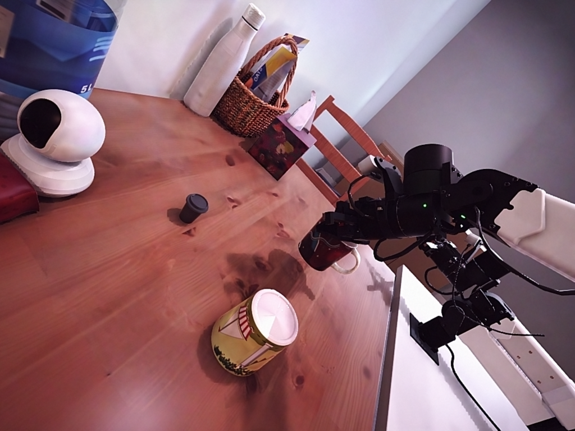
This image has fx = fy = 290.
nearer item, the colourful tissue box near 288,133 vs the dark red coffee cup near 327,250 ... the dark red coffee cup
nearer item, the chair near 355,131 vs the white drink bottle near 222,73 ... the white drink bottle
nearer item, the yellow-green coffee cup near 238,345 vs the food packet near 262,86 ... the yellow-green coffee cup
